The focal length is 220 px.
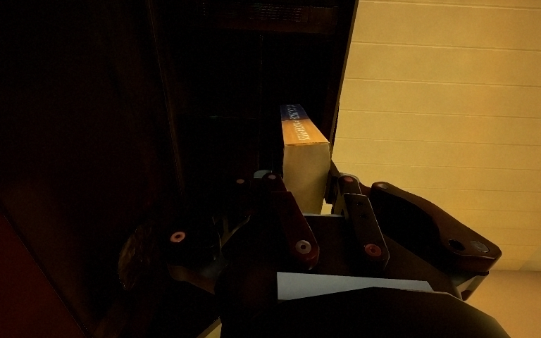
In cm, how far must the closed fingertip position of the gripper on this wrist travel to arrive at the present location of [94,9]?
21.5

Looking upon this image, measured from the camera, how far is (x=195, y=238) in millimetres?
83

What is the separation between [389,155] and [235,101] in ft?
1.68

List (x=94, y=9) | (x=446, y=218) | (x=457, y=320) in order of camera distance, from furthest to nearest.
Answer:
(x=94, y=9) > (x=446, y=218) > (x=457, y=320)

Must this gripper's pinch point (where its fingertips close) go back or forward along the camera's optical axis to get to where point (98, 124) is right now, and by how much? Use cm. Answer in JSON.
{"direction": "forward", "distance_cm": 1.9}

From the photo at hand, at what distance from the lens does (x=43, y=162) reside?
14.8 cm

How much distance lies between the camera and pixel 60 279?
16.5 cm

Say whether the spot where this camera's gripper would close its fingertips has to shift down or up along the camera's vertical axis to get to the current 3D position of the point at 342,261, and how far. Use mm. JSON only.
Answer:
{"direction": "down", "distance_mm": 38}

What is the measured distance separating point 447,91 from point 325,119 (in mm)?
494

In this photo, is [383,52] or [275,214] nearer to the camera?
[275,214]

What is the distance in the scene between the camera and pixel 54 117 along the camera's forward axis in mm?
154

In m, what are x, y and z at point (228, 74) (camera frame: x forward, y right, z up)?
(0.541, -0.103, 0.232)

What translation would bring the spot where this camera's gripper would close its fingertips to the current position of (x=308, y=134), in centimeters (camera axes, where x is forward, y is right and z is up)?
(-1.8, 0.5, 2.1)

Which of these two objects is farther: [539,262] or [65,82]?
[539,262]

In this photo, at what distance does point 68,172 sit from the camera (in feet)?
0.55

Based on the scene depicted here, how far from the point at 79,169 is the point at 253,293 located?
0.19 metres

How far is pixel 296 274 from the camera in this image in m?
0.07

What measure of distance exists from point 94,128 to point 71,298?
0.457 ft

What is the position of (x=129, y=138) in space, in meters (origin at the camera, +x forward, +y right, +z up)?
(0.239, -0.154, 0.033)

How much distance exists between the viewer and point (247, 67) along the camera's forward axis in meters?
0.53

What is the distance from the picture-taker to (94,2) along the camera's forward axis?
184 mm

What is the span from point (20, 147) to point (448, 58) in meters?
0.79

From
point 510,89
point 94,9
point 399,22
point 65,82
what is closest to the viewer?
point 65,82

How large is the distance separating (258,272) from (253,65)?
0.54 m

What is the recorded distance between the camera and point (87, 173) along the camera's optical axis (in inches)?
7.30

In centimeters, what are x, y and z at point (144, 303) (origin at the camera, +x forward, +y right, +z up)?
(28.5, -16.4, -17.4)

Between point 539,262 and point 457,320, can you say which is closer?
point 457,320
